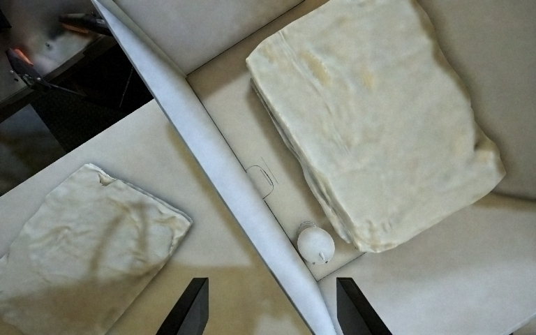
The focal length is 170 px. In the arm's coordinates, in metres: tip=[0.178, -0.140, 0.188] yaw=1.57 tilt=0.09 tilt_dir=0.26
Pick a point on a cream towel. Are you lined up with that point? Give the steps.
Cream towel: pixel (359, 77)
Going straight down, the gripper lands at: (266, 197)
Error right in the picture ≈ 0.108 m
Error up in the picture ≈ 0.156 m
Picture right, in the arm's axes = (cos(yaw), sin(yaw)) = (cos(1.57), sin(1.57)) = (0.001, 1.000)
Picture up, in the arm's axes = (-sin(yaw), cos(yaw)) = (-1.000, 0.001)
Move = error right × picture right + error up × picture up = 0.108 × (0.001, 1.000) + 0.156 × (-1.000, 0.001) = (-0.156, 0.108) m
New position = tip + move = (0.178, -0.140) + (-0.156, 0.108) = (0.022, -0.032) m
Length of the move = √((-0.156)² + 0.108²) = 0.190 m
Lined up (within 0.02 m)? 0.190 ≥ 0.02, so no
